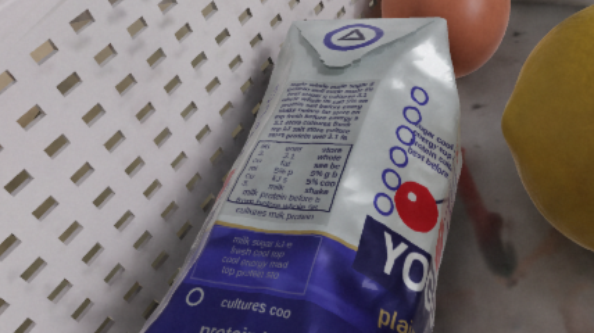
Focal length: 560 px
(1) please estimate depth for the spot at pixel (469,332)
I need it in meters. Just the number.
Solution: 0.124
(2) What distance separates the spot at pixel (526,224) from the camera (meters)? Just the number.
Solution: 0.139
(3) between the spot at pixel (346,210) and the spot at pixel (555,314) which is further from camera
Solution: spot at pixel (555,314)
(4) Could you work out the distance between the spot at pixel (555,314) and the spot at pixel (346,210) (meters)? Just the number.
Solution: 0.060
